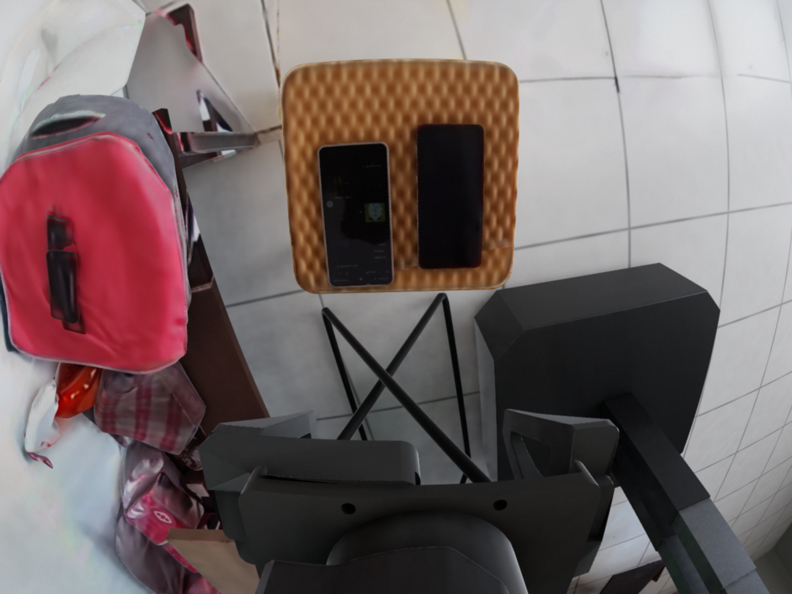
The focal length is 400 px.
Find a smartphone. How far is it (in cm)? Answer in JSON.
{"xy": [358, 167], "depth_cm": 42.3}
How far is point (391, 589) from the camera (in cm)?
6.2
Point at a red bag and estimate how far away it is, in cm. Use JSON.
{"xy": [127, 234], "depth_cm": 38.6}
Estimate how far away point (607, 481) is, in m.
0.121
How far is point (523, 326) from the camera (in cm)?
76.3
